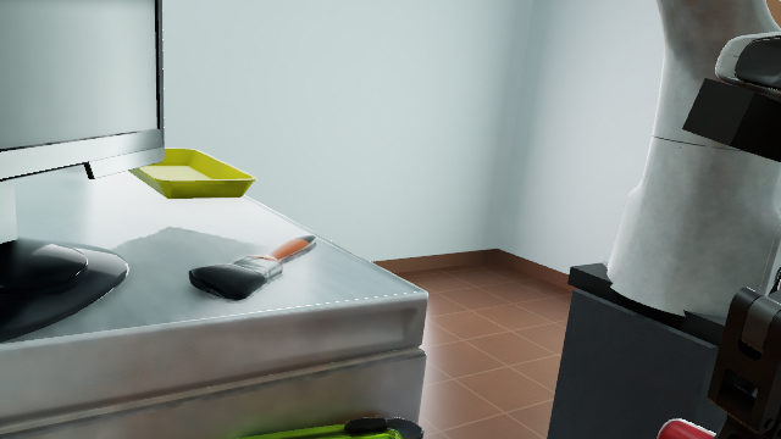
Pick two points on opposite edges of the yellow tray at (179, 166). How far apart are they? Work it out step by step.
Real size ~ 16.9 cm
Opposite edges: (131, 173), (250, 173)
Size in the image = 250 - 131 = 119 px
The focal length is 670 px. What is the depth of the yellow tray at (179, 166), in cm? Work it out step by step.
Depth = focal length * real size / size in the image = 670 * 16.9 / 119 = 95.2 cm
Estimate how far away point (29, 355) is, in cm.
40.1
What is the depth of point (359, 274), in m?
0.61
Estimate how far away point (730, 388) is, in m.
0.29
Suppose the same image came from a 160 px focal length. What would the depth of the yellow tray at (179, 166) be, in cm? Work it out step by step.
Depth = focal length * real size / size in the image = 160 * 16.9 / 119 = 22.7 cm
